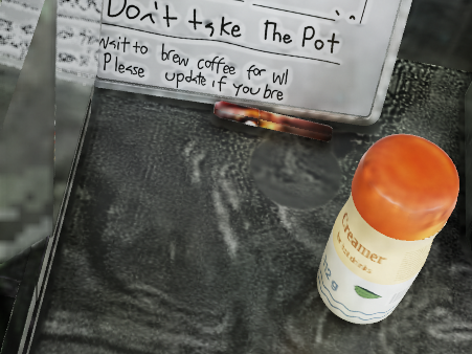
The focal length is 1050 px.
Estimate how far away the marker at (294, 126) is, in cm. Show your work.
Physical span ≈ 6.8 cm
Edge pixels: (258, 118), (331, 134)
Apparent span = √((331 − 258)² + (134 − 118)²) = 75 px
Depth = focal length × physical span ÷ apparent span = 1050 × 6.8 ÷ 75 = 95.2 cm
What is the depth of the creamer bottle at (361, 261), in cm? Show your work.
Physical span ≈ 7.3 cm
Edge pixels: (325, 246), (411, 283)
Apparent span = √((411 − 325)² + (283 − 246)²) = 94 px
Depth = focal length × physical span ÷ apparent span = 1050 × 7.3 ÷ 94 = 81.5 cm
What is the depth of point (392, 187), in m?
0.73
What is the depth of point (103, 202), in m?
0.89
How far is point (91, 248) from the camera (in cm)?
85.8
